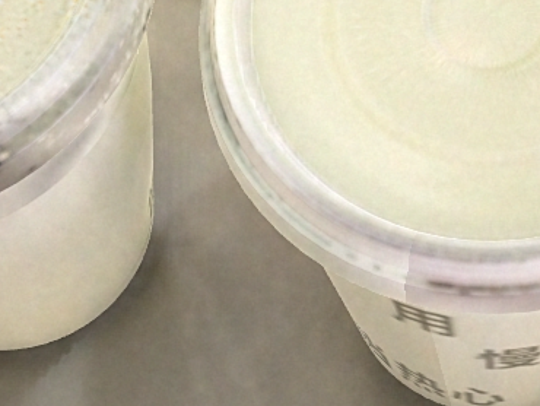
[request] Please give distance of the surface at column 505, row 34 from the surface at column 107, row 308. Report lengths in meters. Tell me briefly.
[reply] approx 0.126 metres
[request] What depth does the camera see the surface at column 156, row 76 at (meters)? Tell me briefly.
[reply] Estimated at 0.416 metres.
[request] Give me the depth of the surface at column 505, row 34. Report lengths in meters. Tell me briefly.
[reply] The depth is 0.296 metres.
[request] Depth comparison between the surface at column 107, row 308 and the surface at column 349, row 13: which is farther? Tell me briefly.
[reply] The surface at column 107, row 308 is the more distant one.
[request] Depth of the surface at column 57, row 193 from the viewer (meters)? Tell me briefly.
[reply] Somewhere near 0.327 metres.
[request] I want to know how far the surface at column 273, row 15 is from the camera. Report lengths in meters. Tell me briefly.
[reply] The surface at column 273, row 15 sits about 0.301 metres away.
